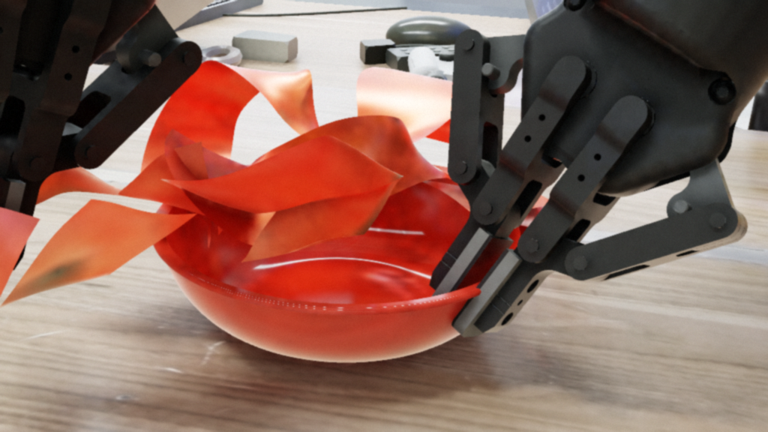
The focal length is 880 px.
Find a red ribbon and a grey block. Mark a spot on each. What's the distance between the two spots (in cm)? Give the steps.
Red ribbon: at (306, 184), depth ≈ 32.3 cm
Grey block: at (259, 43), depth ≈ 103.0 cm
Difference across the image ≈ 22.3 cm
Depth difference = 103.0 - 32.3 = 70.7 cm
Straight-line distance = sqrt(difference across the image^2 + depth difference^2) = sqrt(22.3^2 + 70.7^2) = 74.1 cm
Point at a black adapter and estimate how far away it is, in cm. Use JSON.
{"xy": [370, 55], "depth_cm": 103.4}
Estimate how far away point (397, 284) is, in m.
0.415
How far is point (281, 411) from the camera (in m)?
0.329
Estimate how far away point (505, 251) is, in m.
0.324
